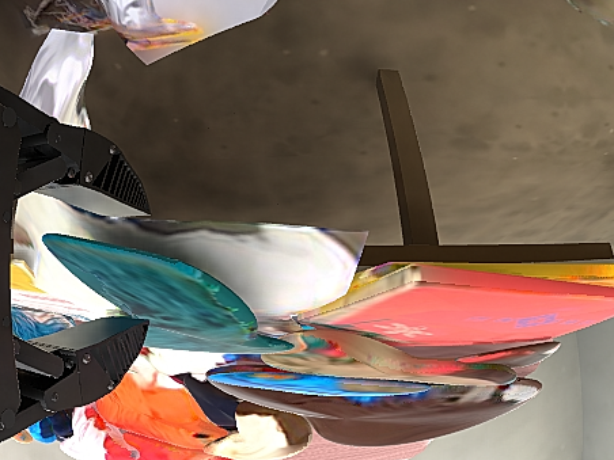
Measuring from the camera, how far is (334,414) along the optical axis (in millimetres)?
405

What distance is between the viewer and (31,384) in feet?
0.270

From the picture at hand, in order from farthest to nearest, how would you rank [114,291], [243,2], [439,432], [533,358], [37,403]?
[439,432] > [243,2] > [533,358] > [114,291] > [37,403]

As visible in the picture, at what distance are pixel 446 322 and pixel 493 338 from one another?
0.329ft

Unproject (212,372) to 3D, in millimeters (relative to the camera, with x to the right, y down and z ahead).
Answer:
(-114, 177, 405)

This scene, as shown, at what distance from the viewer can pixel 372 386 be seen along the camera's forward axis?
341 mm

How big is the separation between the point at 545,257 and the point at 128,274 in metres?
0.328

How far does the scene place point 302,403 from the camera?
0.395 m

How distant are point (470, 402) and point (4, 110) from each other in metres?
0.473

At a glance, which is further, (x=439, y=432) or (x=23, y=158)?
(x=439, y=432)

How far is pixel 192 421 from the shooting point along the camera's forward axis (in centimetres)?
51.0

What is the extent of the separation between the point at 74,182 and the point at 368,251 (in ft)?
0.705

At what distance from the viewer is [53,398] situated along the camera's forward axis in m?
0.084

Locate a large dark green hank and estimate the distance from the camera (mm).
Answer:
(155,296), 190 mm

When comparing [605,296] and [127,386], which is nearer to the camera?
[605,296]

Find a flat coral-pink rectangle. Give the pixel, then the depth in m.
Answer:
(419, 289), 0.189 m

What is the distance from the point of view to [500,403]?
1.222 feet

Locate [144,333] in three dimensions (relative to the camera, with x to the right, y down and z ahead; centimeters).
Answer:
(-7.8, 5.1, 15.5)

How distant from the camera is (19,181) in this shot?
76 mm
